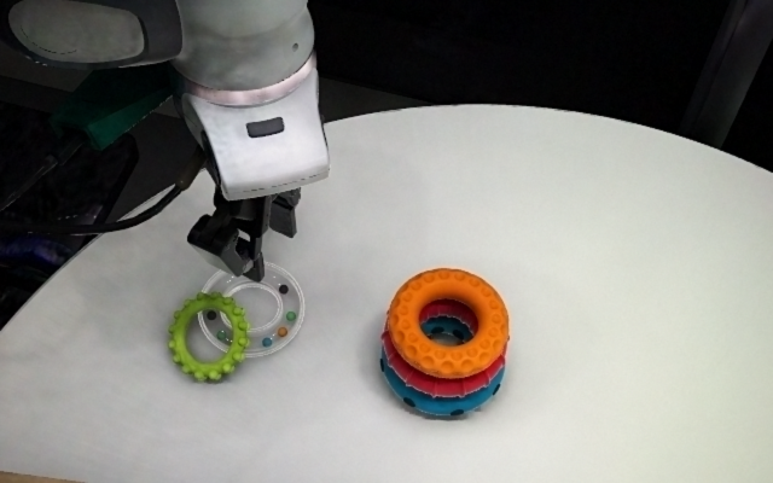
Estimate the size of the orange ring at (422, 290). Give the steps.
Physical size ≈ 8.7 cm
Edges: (388, 323), (508, 323)
Size in pixels = 508 - 388 = 120 px
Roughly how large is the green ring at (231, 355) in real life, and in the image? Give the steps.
Physical size ≈ 6.4 cm
Edges: (193, 374), (225, 297)
Size in pixels = √((225 - 193)² + (374 - 297)²) = 83 px
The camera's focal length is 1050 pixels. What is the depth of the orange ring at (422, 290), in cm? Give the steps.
Distance = focal length · physical size / size in pixels = 1050 · 8.7 / 120 = 76.1 cm
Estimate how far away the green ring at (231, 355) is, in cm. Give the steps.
Distance = focal length · physical size / size in pixels = 1050 · 6.4 / 83 = 81.0 cm
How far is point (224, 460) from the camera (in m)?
0.77
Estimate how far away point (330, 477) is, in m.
0.77
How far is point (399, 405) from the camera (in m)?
0.81
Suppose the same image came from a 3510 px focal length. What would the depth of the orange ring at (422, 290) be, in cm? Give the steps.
Distance = focal length · physical size / size in pixels = 3510 · 8.7 / 120 = 254.5 cm
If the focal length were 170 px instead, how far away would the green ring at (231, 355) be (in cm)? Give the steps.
Distance = focal length · physical size / size in pixels = 170 · 6.4 / 83 = 13.1 cm
